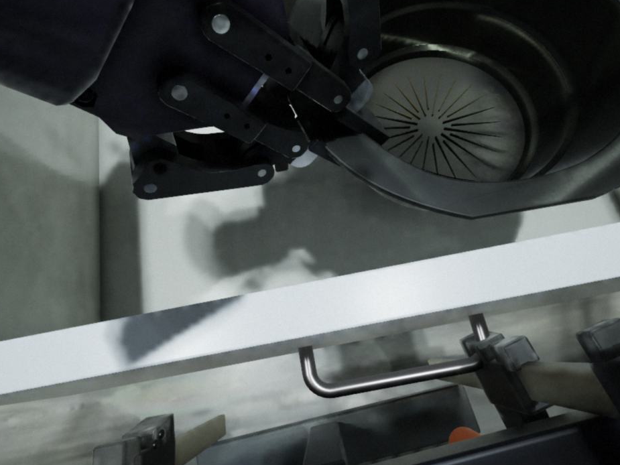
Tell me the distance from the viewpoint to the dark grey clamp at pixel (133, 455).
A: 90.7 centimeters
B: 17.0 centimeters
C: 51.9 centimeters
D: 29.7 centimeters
B: 17.0 centimeters
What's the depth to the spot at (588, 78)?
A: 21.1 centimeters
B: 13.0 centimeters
A: 21.1 centimeters
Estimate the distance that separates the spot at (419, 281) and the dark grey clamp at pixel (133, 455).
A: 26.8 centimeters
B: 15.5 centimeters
B: 15.5 centimeters
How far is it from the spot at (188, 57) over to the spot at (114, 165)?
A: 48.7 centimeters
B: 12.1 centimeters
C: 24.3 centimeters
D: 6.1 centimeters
C: 24.3 centimeters
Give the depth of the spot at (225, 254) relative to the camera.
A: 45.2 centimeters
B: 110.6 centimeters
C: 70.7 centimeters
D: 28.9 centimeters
D: 28.9 centimeters
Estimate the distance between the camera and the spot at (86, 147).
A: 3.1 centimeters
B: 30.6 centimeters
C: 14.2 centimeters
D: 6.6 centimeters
B: 30.6 centimeters
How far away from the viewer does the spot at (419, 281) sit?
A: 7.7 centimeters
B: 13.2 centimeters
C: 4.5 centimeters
B: 13.2 centimeters
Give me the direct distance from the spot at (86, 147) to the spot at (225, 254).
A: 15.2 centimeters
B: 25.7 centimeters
A: 15.2 centimeters
